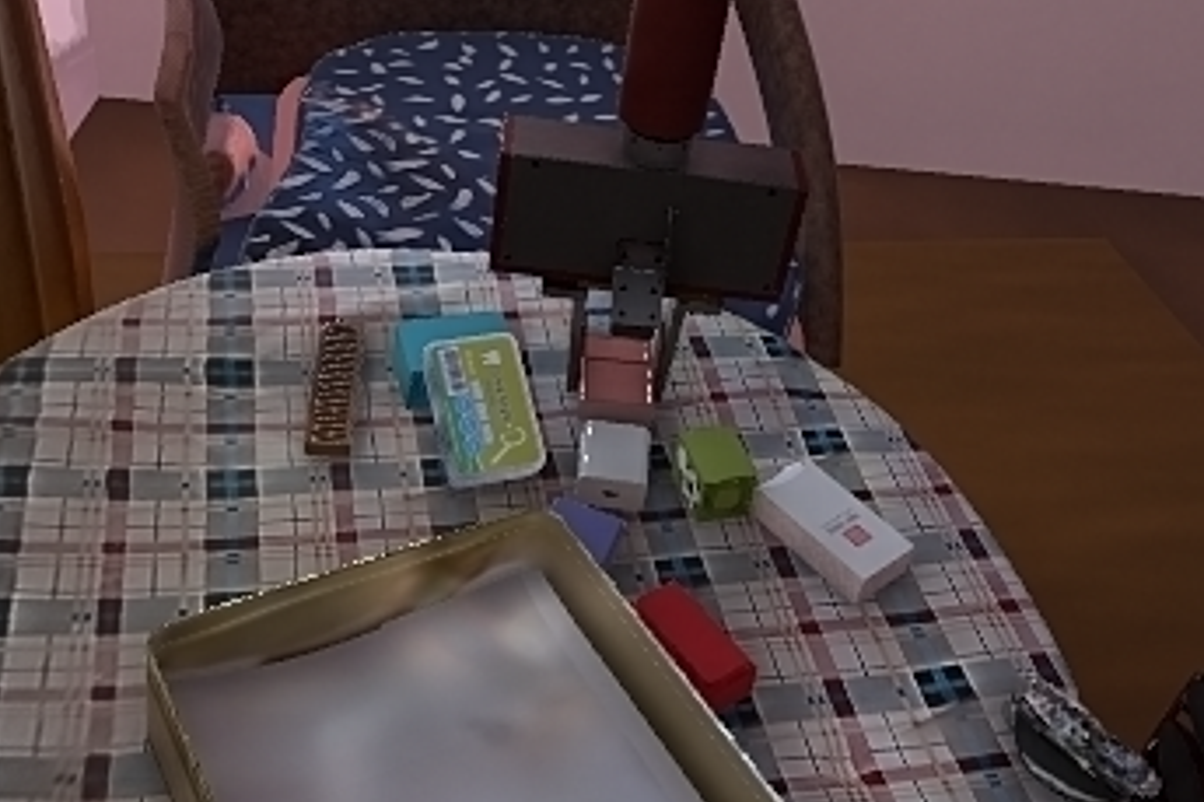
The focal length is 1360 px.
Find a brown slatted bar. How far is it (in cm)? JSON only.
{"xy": [323, 411], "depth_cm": 75.3}
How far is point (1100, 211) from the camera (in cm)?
222.8
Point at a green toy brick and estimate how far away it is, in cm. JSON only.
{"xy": [719, 471], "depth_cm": 72.4}
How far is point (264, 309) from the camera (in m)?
0.814
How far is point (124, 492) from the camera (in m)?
0.692
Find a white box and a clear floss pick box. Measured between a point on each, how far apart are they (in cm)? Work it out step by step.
White box: pixel (813, 523), depth ~ 71.9 cm
Clear floss pick box: pixel (481, 415), depth ~ 73.3 cm
Gap in the image plane ~ 18.6 cm
Depth gap = 73.3 - 71.9 = 1.4 cm
Total distance = sqrt(gap in the image plane**2 + depth gap**2) = sqrt(18.6**2 + 1.4**2) = 18.7 cm
